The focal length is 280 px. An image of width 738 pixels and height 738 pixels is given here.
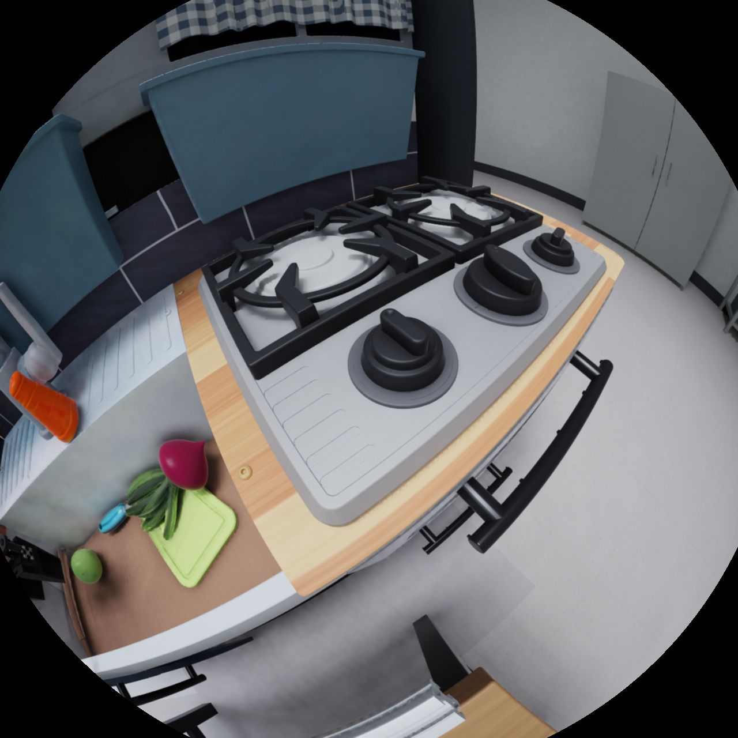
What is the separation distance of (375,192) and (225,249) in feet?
0.516

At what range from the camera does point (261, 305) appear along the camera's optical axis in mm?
140

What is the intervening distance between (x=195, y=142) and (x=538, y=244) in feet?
0.854

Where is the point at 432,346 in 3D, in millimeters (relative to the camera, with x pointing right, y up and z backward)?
(25, 9, -108)

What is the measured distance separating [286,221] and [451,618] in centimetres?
72.7

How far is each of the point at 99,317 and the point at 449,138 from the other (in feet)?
1.379

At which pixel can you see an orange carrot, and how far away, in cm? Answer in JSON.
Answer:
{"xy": [55, 406], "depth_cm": 10.6}

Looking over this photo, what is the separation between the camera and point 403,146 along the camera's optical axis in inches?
9.34

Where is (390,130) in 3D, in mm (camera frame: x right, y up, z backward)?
(21, 240, -213)

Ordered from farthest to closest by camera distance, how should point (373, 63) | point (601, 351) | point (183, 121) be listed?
point (601, 351), point (373, 63), point (183, 121)

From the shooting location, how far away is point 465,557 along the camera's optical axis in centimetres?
48.1

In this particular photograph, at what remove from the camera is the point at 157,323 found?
0.183 meters

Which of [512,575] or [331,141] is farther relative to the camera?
[512,575]

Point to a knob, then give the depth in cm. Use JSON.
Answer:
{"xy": [492, 284], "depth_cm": 13.4}

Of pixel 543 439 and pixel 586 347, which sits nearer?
pixel 543 439

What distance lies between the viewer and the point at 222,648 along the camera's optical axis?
266mm

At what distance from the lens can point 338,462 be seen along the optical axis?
0.321 ft

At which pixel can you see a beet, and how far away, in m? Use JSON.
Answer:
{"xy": [185, 462], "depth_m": 0.171}

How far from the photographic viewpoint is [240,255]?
0.178 m

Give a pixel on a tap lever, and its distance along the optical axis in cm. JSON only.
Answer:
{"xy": [52, 354], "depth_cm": 11.5}

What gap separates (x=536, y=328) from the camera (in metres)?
0.129
